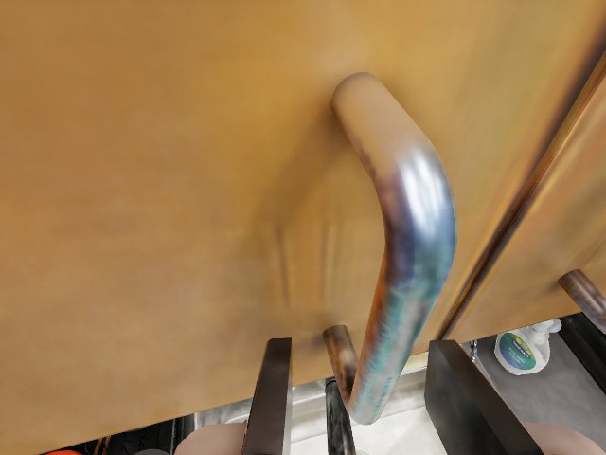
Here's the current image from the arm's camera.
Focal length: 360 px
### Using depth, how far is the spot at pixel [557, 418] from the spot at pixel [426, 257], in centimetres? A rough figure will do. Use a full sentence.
Between the spot at pixel [557, 418] and the spot at pixel [426, 257], the distance is 78 centimeters.

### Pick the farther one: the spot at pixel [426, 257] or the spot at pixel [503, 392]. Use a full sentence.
Of the spot at pixel [426, 257] and the spot at pixel [503, 392], the one with the larger depth is the spot at pixel [503, 392].

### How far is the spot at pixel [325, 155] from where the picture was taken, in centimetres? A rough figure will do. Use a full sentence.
The depth of the spot at pixel [325, 155] is 8 centimeters.

